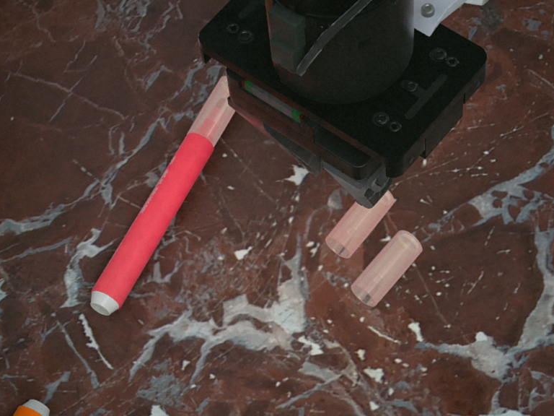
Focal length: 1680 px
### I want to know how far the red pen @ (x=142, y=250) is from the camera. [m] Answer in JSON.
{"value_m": 0.770}

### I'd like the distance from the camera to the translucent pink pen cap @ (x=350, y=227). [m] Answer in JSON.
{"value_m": 0.767}

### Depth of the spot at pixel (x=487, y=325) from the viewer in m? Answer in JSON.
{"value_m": 0.754}

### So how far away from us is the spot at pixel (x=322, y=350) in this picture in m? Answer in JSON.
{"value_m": 0.753}

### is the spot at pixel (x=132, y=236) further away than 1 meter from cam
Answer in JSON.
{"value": false}

